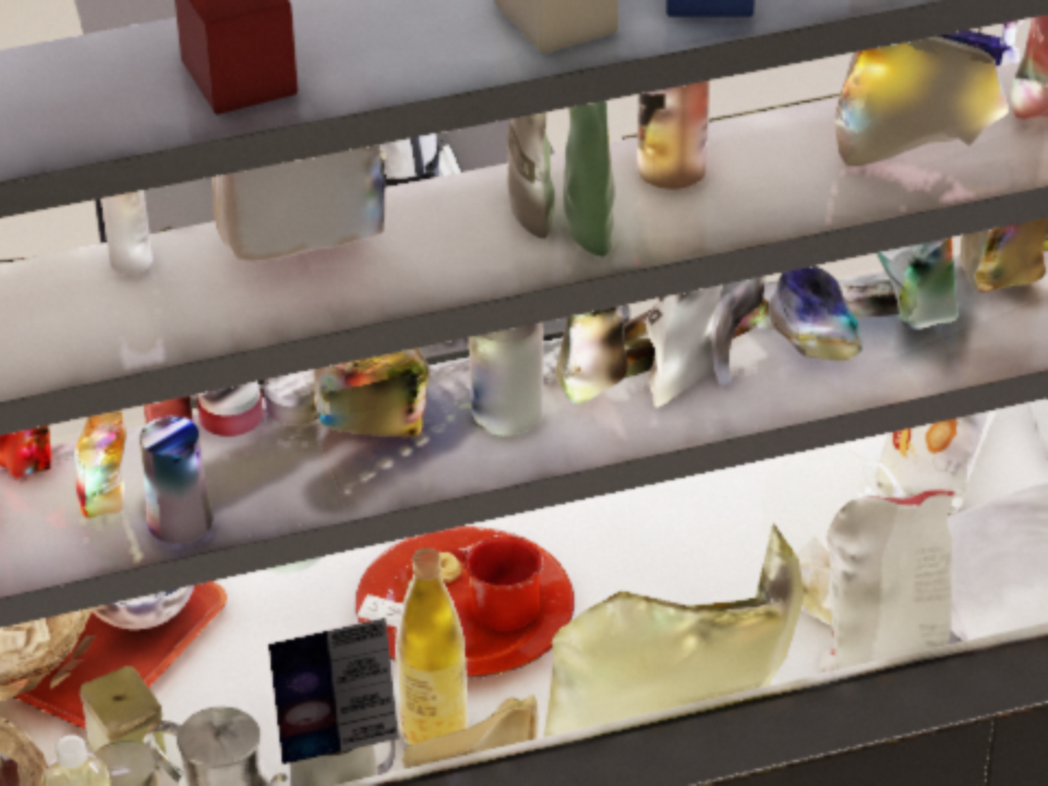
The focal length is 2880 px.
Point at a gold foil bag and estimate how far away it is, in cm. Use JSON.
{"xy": [638, 645], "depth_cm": 308.8}
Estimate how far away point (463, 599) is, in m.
3.460
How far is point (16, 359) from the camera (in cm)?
269.6
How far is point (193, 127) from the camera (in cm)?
255.2
